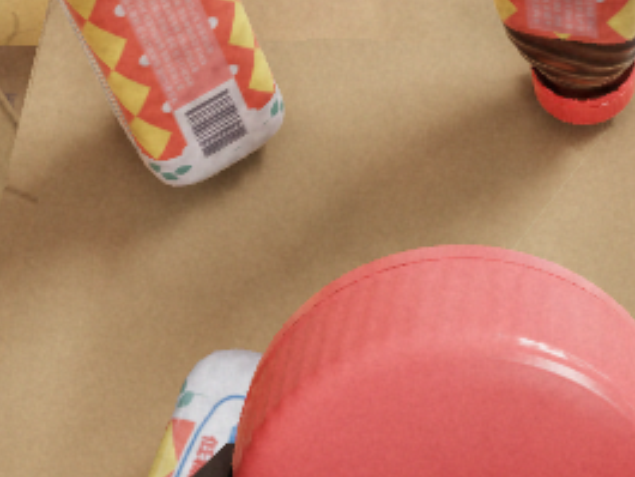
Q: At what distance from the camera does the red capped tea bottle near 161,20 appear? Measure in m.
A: 0.489 meters.
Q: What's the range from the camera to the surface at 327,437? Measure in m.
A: 0.116 meters.
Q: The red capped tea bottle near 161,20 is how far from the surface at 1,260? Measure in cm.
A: 14.0 centimeters.
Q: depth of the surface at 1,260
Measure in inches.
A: 22.8 inches.
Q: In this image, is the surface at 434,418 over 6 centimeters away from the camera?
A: Yep.
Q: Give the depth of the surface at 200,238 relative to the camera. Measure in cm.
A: 56.8 centimeters.
